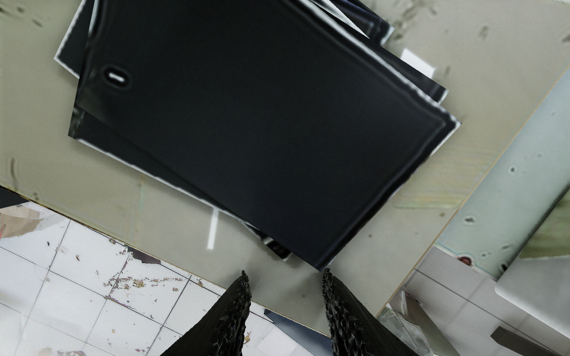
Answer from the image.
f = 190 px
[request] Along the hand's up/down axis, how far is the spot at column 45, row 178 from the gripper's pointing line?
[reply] Up 5.1 cm.
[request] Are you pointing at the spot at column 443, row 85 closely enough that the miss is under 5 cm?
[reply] No.
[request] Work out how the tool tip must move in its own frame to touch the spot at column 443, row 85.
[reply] Right 6.4 cm, up 9.1 cm, forward 1.3 cm.
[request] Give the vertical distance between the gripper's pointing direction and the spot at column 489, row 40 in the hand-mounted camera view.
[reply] Up 10.7 cm.
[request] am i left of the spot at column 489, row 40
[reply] Yes.
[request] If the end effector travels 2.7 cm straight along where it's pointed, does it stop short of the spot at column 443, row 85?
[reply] No.
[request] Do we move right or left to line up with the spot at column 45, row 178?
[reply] Left.
